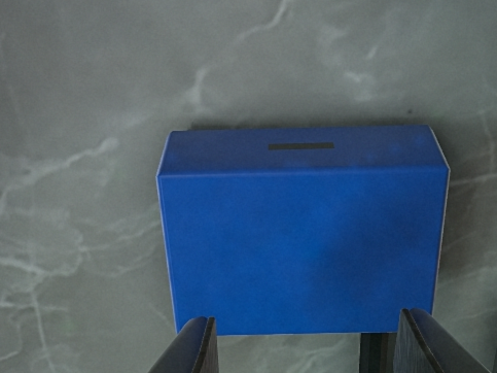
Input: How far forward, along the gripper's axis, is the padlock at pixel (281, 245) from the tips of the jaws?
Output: Around 3.0 cm to go.
